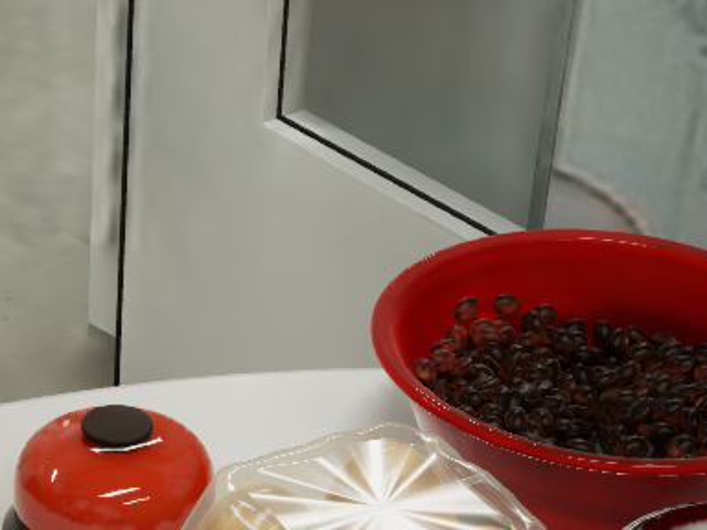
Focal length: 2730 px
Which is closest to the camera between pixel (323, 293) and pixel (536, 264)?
pixel (536, 264)
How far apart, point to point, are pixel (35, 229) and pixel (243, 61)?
~0.60 m
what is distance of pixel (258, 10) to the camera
~2.08 m
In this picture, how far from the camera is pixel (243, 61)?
~2.11 m
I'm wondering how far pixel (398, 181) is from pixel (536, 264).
~1.06 m
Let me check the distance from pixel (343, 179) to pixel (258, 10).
~0.15 m
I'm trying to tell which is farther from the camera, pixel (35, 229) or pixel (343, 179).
pixel (35, 229)
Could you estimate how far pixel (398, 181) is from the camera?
~2.04 m
